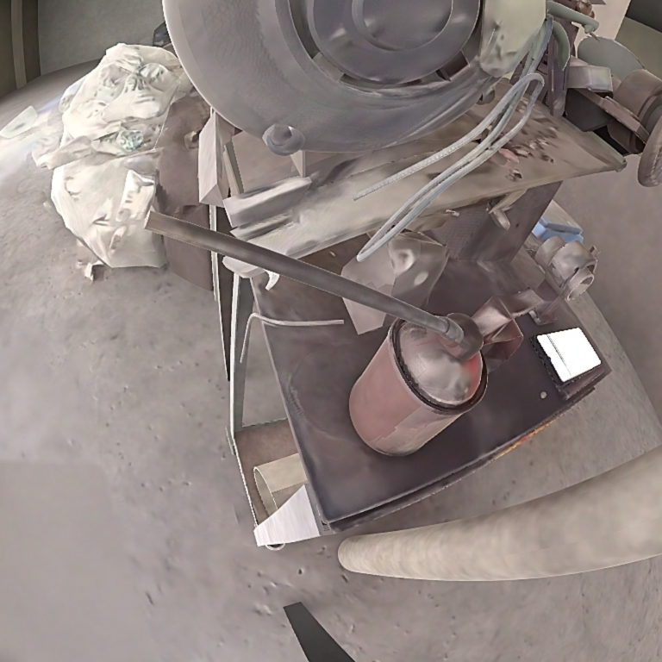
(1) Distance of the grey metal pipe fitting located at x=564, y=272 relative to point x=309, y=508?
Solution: 15.4 in
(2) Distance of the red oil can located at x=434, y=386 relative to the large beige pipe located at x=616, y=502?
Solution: 9.2 in
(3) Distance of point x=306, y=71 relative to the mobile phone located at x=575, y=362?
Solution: 17.8 in
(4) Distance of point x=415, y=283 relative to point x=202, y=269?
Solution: 47.8 in
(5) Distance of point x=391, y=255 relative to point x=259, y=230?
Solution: 3.4 in
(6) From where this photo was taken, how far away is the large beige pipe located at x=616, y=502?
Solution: 7.3 in
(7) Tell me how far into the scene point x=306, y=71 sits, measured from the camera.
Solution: 4.0 in
